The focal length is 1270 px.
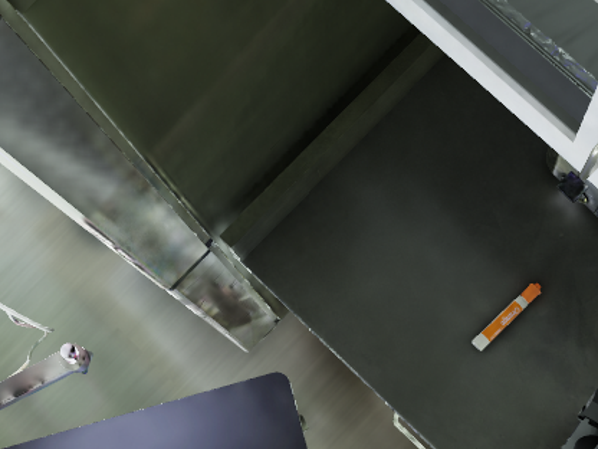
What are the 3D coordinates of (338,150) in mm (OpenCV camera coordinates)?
(54, -102, 1749)

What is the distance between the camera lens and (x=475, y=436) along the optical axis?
5.585 ft

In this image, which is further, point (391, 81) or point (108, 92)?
point (391, 81)

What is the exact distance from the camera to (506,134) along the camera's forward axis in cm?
178.5

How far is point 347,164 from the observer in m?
1.798

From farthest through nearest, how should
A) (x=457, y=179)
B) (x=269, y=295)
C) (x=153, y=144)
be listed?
1. (x=269, y=295)
2. (x=457, y=179)
3. (x=153, y=144)

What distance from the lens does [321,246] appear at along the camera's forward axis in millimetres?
1777

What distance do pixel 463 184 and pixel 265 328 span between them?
2.716ft

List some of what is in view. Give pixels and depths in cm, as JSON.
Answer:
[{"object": "orange marker", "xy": [483, 340], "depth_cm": 171.0}]

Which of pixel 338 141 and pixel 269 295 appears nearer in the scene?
pixel 338 141

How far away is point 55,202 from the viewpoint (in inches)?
48.80

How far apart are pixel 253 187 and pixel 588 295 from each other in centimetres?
47.9

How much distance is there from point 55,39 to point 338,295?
33.06 inches

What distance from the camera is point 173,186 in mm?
1460

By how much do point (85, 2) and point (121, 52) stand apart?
117 mm

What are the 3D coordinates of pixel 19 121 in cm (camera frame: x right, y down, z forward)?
(-23.0, -8.4, 105.1)

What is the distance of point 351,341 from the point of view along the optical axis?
5.727 feet

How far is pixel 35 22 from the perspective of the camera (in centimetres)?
95.2
